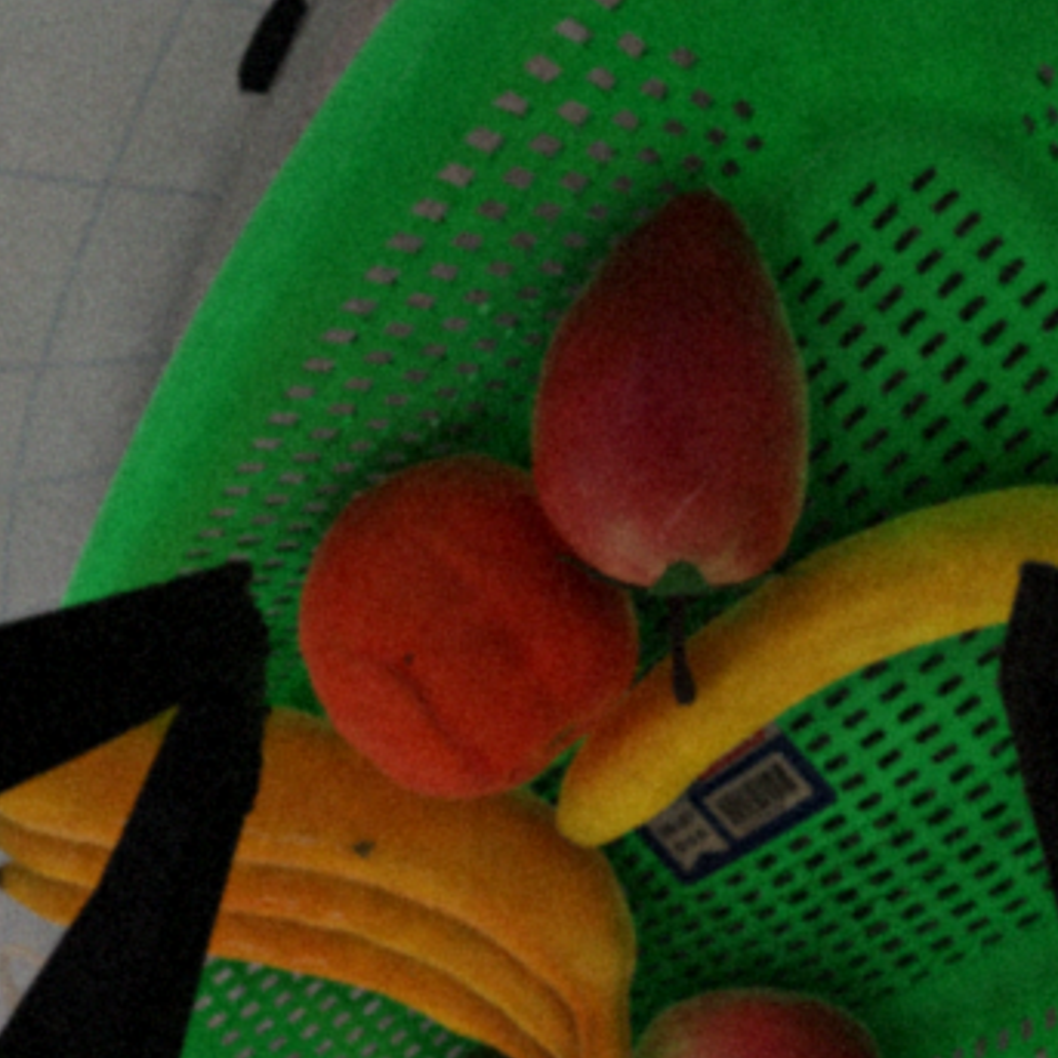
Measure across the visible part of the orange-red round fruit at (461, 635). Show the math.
Real size ~ 7.2 cm
Edge pixels: (350, 502), (561, 754)
Size in pixels = sqrt((561 - 350)**2 + (754 - 502)**2) = 329 px
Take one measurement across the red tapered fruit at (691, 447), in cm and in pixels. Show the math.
Real size ~ 5.1 cm
Edge pixels: (530, 447), (807, 447)
Size in pixels = 807 - 530 = 277 px
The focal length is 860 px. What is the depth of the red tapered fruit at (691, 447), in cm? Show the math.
Depth = focal length * real size / size in pixels = 860 * 5.1 / 277 = 15.8 cm
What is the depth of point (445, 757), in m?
0.157
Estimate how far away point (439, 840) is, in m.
0.197
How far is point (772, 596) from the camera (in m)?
0.174
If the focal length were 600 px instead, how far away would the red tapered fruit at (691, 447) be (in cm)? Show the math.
Depth = focal length * real size / size in pixels = 600 * 5.1 / 277 = 11.0 cm
